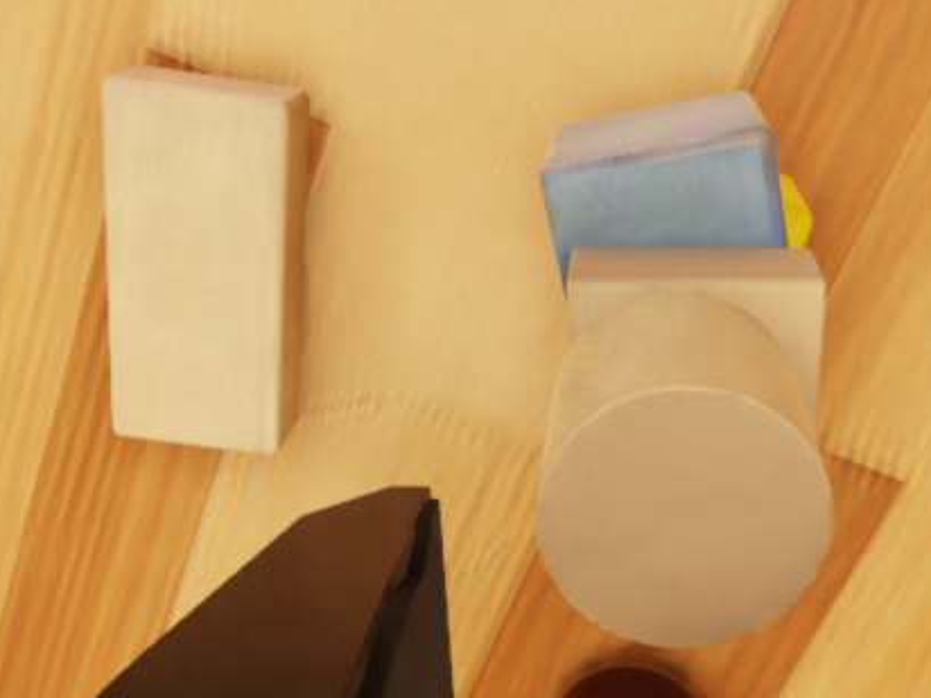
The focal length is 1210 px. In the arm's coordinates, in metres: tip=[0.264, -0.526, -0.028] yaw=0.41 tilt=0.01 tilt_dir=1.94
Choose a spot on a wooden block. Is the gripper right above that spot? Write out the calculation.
Wooden block: at (796, 319)
Where the gripper would land: (721, 534)
Offset right in the image ≈ 0.011 m
Offset up in the image ≈ 0.012 m
Image right, in the arm's axes = (cos(yaw), sin(yaw)) = (cos(0.41), sin(0.41)) = (0.917, 0.399)
Image up, in the arm's axes = (-sin(yaw), cos(yaw)) = (-0.399, 0.917)
Move = offset right × image right + offset up × image up = 0.011 × (0.917, 0.399) + 0.012 × (-0.399, 0.917) = (0.005, 0.015) m
New position = tip + move = (0.264, -0.526) + (0.005, 0.015) = (0.269, -0.511) m
Distance to move = √(0.005² + 0.015²) = 0.016 m
Lined up (within 0.02 m)? 0.016 < 0.02, so yes
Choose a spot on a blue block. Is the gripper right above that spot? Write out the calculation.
Blue block: at (615, 202)
Where the gripper would land: (721, 534)
Offset right in the image ≈ -0.011 m
Offset up in the image ≈ 0.022 m
Image right, in the arm's axes = (cos(yaw), sin(yaw)) = (cos(0.41), sin(0.41)) = (0.917, 0.399)
Image up, in the arm's axes = (-sin(yaw), cos(yaw)) = (-0.399, 0.917)
Move = offset right × image right + offset up × image up = -0.011 × (0.917, 0.399) + 0.022 × (-0.399, 0.917) = (-0.019, 0.016) m
New position = tip + move = (0.264, -0.526) + (-0.019, 0.016) = (0.245, -0.510) m
Distance to move = √((-0.019)² + 0.016²) = 0.025 m
Lined up (within 0.02 m)? 0.025 ≥ 0.02, so no
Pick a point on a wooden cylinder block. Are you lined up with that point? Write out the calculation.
Wooden cylinder block: at (670, 400)
Where the gripper would land: (721, 534)
Offset right in the image ≈ -0.006 m
Offset up in the image ≈ 0.014 m
Image right, in the arm's axes = (cos(yaw), sin(yaw)) = (cos(0.41), sin(0.41)) = (0.917, 0.399)
Image up, in the arm's axes = (-sin(yaw), cos(yaw)) = (-0.399, 0.917)
Move = offset right × image right + offset up × image up = -0.006 × (0.917, 0.399) + 0.014 × (-0.399, 0.917) = (-0.011, 0.010) m
New position = tip + move = (0.264, -0.526) + (-0.011, 0.010) = (0.253, -0.516) m
Distance to move = √((-0.011)² + 0.010²) = 0.015 m
Lined up (within 0.02 m)? 0.015 < 0.02, so yes
